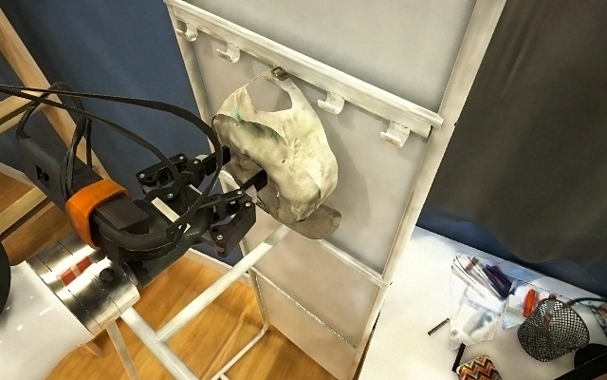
The Euclidean distance from the mesh pen cup near (528, 338) to the beige cap near (284, 135) measures 76 centimetres.
Subtracting the depth of pixel (604, 182) from that of the sheet near (473, 295) gives 26 centimetres.
In this photo, of the mesh pen cup near (528, 338) and pixel (323, 47), the more distant one is the mesh pen cup near (528, 338).
The camera is separated from the beige cap near (284, 135) by 36 centimetres.
